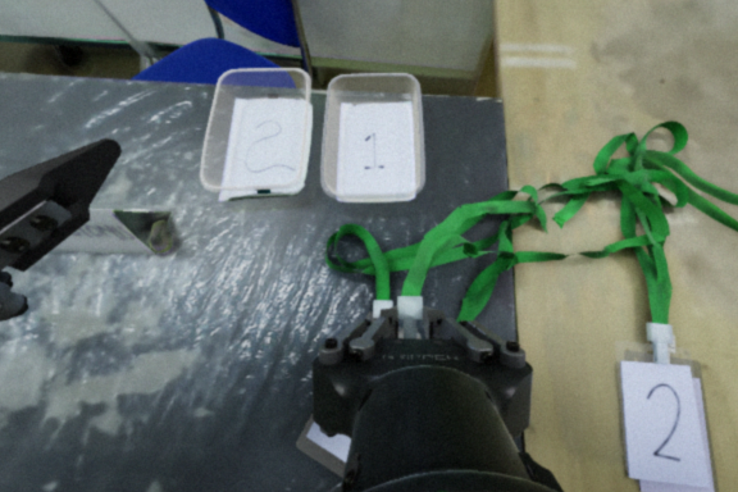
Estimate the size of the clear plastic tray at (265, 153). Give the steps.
True span ≈ 16.9 cm
Edge pixels: (256, 68), (256, 198)
Span in the image = 198 - 68 = 130 px
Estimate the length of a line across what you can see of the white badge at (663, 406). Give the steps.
True span ≈ 7.9 cm
Edge pixels: (621, 413), (699, 402)
Span in the image = sqrt((699 - 621)^2 + (413 - 402)^2) = 79 px
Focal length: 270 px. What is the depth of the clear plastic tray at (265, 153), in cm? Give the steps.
Depth = focal length * true span / span in the image = 270 * 16.9 / 130 = 35.1 cm
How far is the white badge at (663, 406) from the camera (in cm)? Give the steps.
Depth = focal length * true span / span in the image = 270 * 7.9 / 79 = 27.0 cm
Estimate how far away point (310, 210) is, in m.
0.326
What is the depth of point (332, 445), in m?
0.208
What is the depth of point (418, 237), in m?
0.317
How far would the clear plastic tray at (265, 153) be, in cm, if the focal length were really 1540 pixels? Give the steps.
Depth = focal length * true span / span in the image = 1540 * 16.9 / 130 = 200.2 cm
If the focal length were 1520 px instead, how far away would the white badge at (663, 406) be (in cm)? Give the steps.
Depth = focal length * true span / span in the image = 1520 * 7.9 / 79 = 152.0 cm
